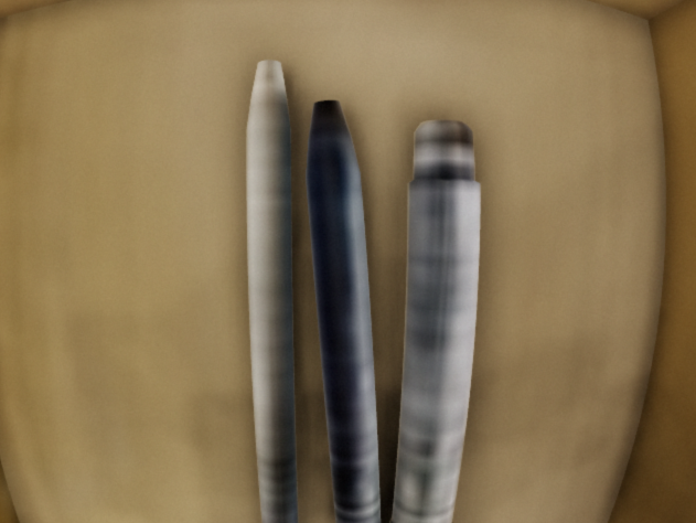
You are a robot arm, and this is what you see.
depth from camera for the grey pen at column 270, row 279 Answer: 4.2 in
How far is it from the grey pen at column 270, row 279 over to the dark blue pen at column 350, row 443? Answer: 1.8 in
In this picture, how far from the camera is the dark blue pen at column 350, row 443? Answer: 4.3 in
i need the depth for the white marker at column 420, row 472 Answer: 4.3 in
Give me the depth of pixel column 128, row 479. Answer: 4.8 in
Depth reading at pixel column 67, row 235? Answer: 4.4 in
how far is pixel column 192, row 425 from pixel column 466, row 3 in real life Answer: 5.6 in
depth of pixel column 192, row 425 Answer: 4.8 in
